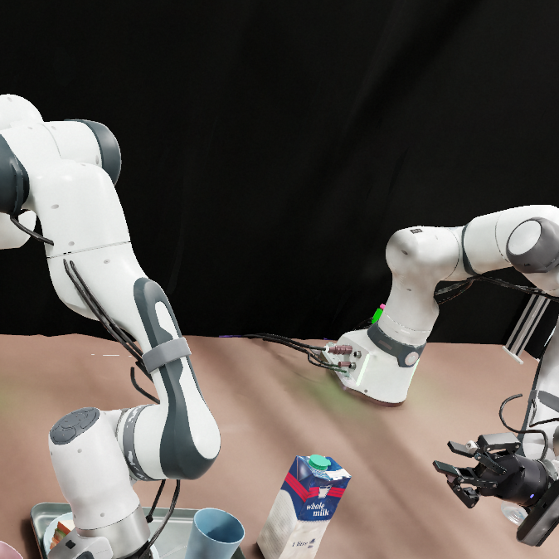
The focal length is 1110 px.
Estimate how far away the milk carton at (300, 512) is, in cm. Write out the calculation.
Physical size ≈ 9.6 cm
Edges: (274, 501), (327, 525)
Size in pixels = √((327 − 274)² + (525 − 501)²) = 58 px
Distance = focal length × physical size / size in pixels = 1110 × 9.6 / 58 = 183.7 cm
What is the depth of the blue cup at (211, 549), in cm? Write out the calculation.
Physical size ≈ 7.1 cm
Edges: (187, 543), (232, 554)
Size in pixels = √((232 − 187)² + (554 − 543)²) = 46 px
Distance = focal length × physical size / size in pixels = 1110 × 7.1 / 46 = 171.3 cm
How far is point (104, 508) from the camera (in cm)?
136.0
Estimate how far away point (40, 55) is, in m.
1.899
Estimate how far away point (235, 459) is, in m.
2.062
